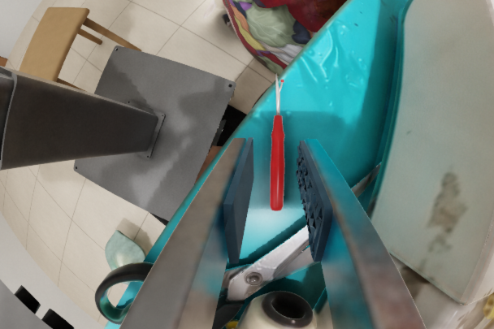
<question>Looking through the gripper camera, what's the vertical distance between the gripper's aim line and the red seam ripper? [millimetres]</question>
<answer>4 millimetres up</answer>
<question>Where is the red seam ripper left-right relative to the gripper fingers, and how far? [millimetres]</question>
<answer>3 millimetres right</answer>
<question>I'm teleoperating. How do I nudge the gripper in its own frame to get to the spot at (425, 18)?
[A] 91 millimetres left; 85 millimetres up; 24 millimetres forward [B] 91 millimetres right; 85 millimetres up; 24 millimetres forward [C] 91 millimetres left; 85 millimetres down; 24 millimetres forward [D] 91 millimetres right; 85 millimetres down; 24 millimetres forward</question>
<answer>B</answer>
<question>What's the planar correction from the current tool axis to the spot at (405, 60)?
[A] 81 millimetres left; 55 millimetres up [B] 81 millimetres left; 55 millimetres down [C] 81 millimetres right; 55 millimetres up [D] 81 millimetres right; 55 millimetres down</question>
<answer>C</answer>
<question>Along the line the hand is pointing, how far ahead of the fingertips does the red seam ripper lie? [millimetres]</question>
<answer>25 millimetres</answer>
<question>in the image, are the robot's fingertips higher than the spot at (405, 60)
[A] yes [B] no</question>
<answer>B</answer>
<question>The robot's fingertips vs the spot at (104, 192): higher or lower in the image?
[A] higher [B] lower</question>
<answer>A</answer>
